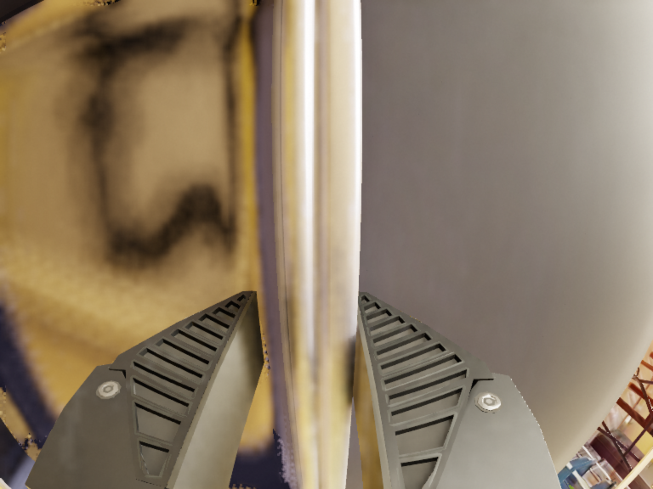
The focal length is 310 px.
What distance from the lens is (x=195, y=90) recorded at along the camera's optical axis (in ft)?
0.308

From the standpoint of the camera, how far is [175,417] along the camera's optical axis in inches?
1.71

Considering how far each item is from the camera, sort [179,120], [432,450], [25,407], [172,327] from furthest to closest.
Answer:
[25,407], [179,120], [172,327], [432,450]

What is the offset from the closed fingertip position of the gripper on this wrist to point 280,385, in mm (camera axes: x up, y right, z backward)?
(-33, -13, -28)

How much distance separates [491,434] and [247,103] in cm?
11.0

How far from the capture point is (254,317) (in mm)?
88

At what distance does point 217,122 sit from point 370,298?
0.253 feet

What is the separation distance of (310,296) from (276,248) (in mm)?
35

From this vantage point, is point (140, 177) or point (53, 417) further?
point (53, 417)

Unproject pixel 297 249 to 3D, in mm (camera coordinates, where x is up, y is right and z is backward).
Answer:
(-1, -6, -63)

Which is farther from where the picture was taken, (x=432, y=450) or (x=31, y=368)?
(x=31, y=368)

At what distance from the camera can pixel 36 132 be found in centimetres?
8.6

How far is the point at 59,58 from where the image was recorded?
0.258 feet

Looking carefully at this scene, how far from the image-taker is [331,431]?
80 millimetres

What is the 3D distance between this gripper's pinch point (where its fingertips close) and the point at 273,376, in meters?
0.046

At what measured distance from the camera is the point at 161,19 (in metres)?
0.083

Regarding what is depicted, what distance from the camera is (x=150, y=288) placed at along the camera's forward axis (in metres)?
0.112

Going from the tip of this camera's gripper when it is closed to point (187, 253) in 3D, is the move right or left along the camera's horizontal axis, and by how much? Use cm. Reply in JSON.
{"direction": "left", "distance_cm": 4.6}

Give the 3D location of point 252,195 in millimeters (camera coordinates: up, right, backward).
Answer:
(17, -25, -104)

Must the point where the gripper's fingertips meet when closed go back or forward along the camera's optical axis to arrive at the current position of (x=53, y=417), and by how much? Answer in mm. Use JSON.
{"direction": "forward", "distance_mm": 33}

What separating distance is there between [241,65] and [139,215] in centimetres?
6.6

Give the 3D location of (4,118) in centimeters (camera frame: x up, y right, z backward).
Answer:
(5.8, -14.7, -8.0)

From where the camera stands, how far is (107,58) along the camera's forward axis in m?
0.084

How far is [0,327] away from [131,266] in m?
0.118

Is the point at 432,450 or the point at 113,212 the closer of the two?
the point at 432,450

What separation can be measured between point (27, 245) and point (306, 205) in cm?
14.0

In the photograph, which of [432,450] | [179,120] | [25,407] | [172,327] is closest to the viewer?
[432,450]
